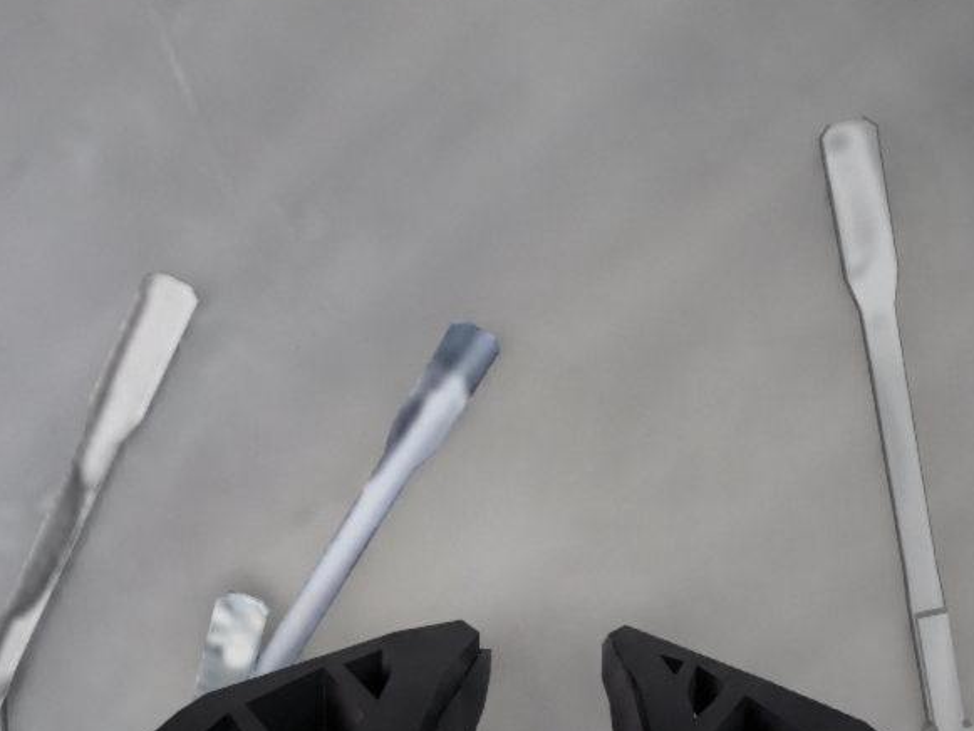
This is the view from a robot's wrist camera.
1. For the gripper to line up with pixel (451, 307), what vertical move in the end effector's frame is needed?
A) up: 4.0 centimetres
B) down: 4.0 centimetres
A
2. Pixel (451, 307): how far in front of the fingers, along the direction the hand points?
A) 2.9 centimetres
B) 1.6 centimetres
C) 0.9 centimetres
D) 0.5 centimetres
A
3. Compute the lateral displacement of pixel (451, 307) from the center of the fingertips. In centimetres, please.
Left: 1.4 centimetres
